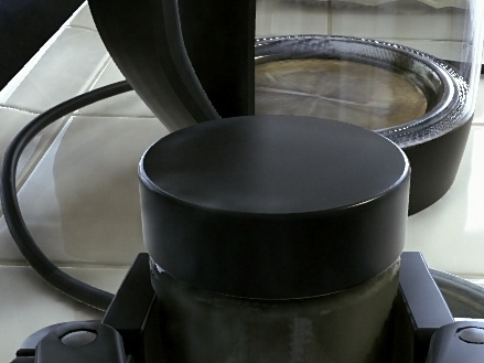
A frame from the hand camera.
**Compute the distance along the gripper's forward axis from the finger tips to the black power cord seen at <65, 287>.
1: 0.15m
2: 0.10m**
1

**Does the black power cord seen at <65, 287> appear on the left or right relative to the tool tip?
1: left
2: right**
1

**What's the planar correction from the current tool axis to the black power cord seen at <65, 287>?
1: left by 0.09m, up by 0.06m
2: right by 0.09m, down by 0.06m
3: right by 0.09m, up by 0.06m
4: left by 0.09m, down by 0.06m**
4

